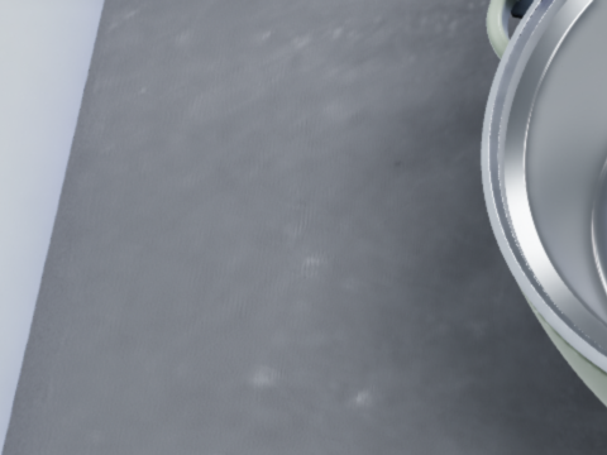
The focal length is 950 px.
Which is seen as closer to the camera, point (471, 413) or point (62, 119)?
point (471, 413)

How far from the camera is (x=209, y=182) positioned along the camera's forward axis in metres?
0.685

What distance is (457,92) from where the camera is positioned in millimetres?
623

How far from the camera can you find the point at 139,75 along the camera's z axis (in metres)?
0.765

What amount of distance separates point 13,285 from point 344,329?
0.260 metres

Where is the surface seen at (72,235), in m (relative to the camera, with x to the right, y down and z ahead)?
(-0.173, 0.006, 0.723)

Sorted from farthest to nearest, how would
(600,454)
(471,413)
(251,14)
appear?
(251,14) > (471,413) > (600,454)

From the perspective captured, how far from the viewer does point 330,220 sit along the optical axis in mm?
625

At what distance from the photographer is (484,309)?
1.807 feet

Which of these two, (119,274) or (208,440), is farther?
(119,274)

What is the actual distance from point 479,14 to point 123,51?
0.303 meters

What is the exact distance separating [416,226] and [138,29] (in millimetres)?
326

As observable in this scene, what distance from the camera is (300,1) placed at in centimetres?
72.1

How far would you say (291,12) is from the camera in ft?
2.363

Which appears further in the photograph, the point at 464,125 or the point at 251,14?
the point at 251,14

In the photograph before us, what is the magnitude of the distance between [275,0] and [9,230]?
10.31 inches

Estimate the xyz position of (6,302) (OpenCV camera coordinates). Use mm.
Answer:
(-211, 54, 690)

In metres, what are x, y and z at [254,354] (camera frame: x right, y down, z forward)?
(-0.031, 0.081, 0.608)

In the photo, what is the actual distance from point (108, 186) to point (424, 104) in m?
0.253

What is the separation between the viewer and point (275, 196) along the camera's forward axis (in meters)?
0.653

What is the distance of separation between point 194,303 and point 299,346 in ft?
0.294

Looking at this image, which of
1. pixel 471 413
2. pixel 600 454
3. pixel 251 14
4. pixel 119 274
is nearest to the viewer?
pixel 600 454

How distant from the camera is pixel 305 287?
0.612 metres
